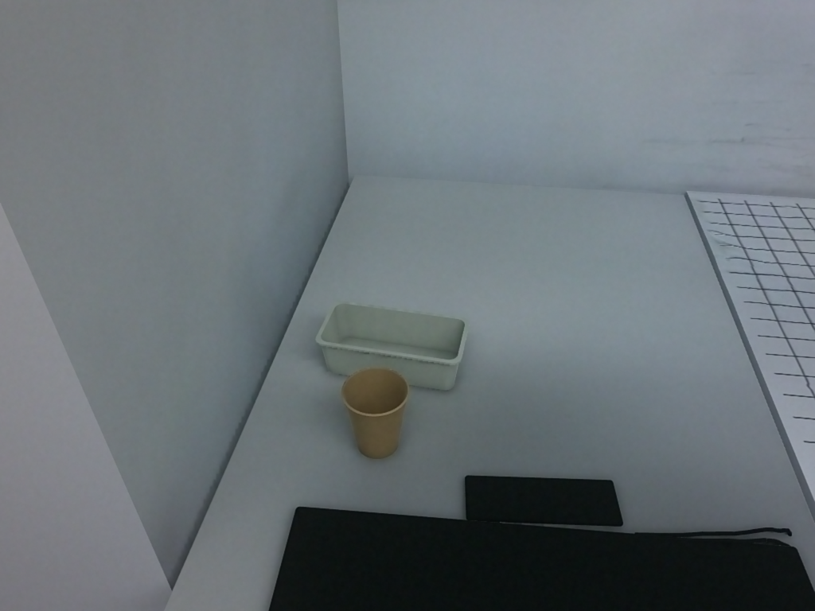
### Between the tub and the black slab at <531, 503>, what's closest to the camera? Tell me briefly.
The black slab is closest.

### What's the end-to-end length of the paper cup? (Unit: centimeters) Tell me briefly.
Best guess, 10.6cm.

